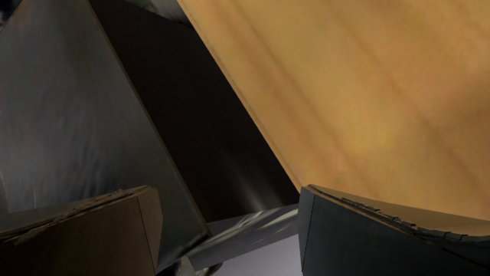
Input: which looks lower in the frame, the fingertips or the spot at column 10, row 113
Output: The fingertips.
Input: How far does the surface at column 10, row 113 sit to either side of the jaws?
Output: Left 6.4 inches.
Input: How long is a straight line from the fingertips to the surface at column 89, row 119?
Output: 8.0 inches.
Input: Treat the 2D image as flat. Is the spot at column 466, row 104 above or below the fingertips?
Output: Above.
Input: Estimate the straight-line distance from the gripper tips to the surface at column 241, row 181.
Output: 8.5 inches.
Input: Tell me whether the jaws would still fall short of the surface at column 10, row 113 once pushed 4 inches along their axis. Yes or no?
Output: Yes.
